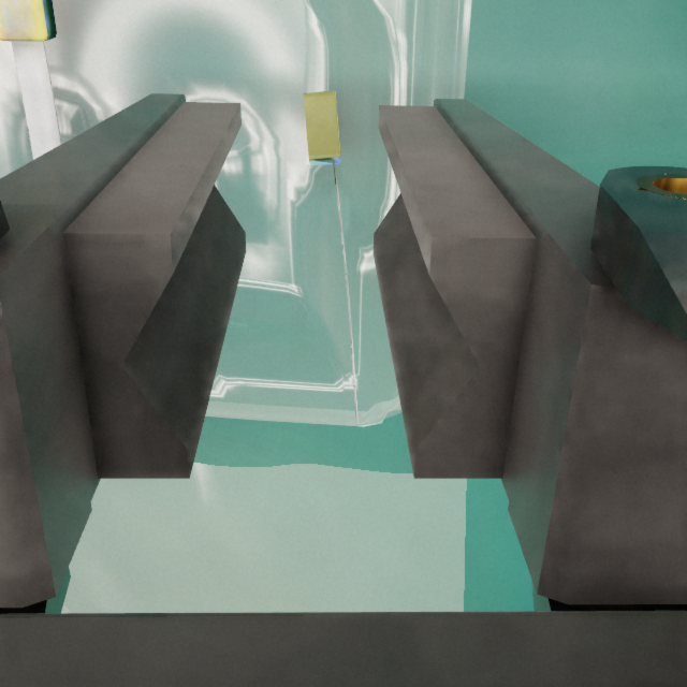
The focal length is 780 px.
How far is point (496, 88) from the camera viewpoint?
0.147 metres

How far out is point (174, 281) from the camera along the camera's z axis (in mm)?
78

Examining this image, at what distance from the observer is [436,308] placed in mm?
75

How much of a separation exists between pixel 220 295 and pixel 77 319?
0.105 ft

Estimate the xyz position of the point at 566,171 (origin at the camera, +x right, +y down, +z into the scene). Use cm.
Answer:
(2.0, -1.6, 7.0)

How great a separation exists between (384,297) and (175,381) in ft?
0.113

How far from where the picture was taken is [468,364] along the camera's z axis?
2.46 inches

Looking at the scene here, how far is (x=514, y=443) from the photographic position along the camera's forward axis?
62 millimetres

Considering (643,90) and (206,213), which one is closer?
(206,213)

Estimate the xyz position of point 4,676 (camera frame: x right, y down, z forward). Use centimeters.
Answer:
(-0.9, 0.9, 2.0)

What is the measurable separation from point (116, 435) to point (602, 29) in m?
0.123

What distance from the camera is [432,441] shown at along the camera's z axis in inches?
2.49

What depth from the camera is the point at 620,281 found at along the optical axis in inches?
1.63

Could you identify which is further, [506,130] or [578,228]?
[506,130]

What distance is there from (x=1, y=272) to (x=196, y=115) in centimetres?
5.7

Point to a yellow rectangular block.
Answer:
[325, 137]

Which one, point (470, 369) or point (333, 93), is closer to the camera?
point (470, 369)

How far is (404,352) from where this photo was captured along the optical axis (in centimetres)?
7.7
